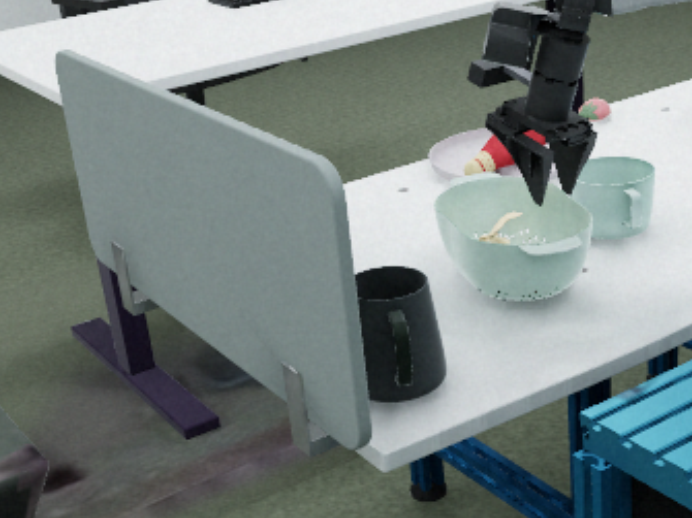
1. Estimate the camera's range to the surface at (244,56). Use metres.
2.34 meters
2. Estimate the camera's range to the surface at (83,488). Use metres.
2.37 meters
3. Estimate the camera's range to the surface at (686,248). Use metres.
1.68 meters
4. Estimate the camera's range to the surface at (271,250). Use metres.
1.31 meters
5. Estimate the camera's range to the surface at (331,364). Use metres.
1.26 meters
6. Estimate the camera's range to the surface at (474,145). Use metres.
2.18 meters
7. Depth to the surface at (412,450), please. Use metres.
1.30 meters
